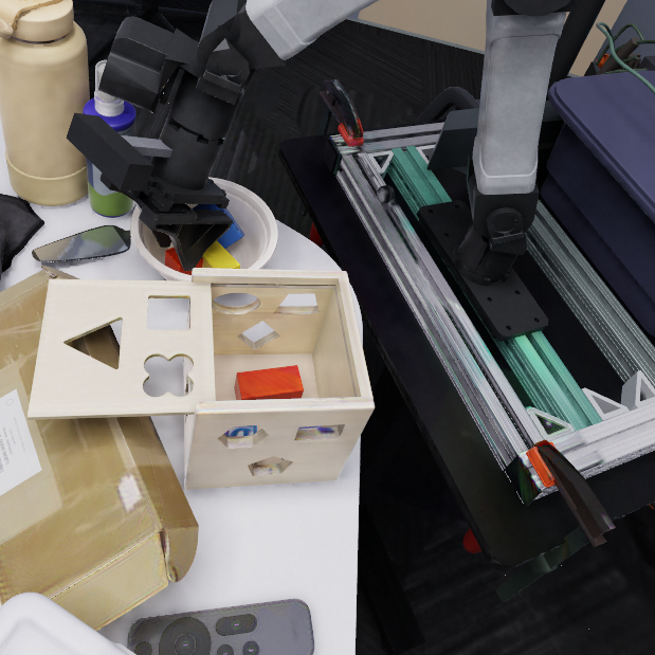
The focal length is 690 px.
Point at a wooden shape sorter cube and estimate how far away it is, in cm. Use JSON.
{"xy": [323, 328], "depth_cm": 67.0}
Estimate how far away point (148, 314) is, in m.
0.719
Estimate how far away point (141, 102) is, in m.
0.617
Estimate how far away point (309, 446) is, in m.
0.578
